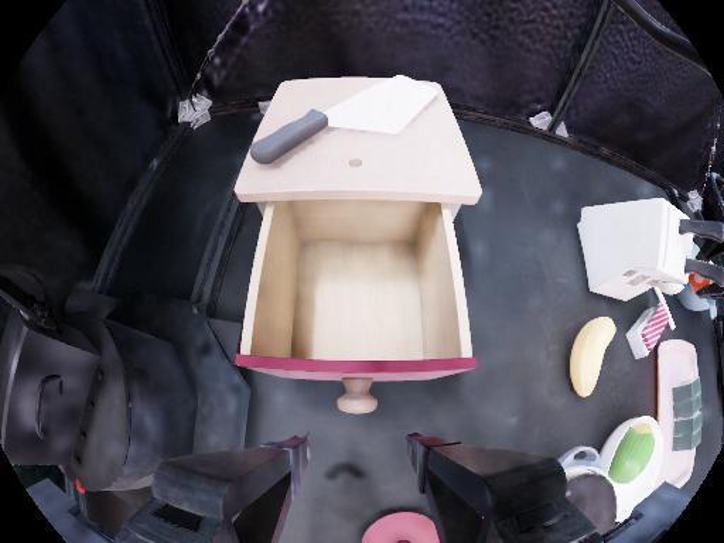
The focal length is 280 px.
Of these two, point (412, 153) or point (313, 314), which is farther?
point (313, 314)

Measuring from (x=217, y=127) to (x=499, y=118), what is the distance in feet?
1.44

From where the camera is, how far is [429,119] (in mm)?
181

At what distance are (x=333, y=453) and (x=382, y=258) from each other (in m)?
0.17

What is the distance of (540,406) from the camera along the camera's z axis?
0.625 ft

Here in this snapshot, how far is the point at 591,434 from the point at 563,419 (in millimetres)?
49

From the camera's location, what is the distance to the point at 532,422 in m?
0.18

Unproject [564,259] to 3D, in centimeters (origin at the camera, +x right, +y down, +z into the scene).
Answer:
(23.1, -1.4, 25.6)

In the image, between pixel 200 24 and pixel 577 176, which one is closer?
pixel 200 24

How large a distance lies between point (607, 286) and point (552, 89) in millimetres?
307

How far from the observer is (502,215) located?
27.9 centimetres

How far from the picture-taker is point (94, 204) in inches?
8.45

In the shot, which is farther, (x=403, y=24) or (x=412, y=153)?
(x=403, y=24)

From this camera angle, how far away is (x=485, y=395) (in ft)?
0.65

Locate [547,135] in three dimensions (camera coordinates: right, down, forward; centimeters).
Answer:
(30.7, -22.5, 34.5)

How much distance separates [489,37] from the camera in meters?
0.24

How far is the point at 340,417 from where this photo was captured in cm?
19.2
